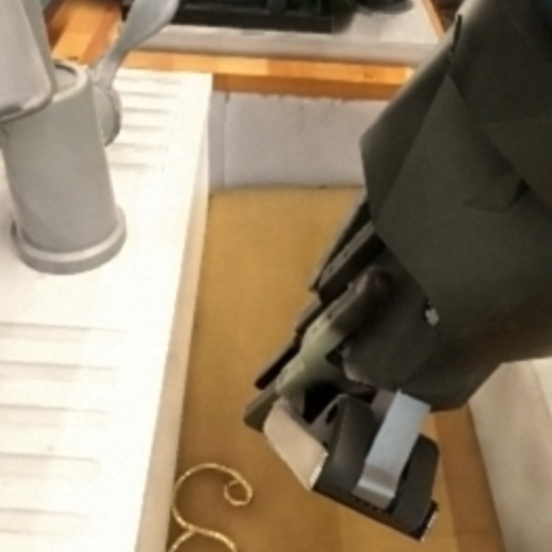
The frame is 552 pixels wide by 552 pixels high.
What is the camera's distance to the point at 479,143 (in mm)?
112

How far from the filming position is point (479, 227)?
0.376ft

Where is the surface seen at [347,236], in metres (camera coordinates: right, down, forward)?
(0.025, -0.014, 0.218)

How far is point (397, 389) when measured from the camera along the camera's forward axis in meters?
0.139

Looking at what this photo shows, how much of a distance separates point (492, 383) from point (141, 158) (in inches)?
8.17

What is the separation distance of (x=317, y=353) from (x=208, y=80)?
25.2 centimetres

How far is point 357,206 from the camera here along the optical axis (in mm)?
216

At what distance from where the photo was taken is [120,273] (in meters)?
0.253

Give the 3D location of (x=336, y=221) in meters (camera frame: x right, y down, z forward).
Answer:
(0.041, -0.037, 0.421)

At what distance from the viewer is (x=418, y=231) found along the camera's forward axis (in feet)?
0.404

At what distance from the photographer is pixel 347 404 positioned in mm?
141

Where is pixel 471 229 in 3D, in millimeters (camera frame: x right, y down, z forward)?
(37, -9, 116)

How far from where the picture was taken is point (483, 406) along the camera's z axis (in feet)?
0.972

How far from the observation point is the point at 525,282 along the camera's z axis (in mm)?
112
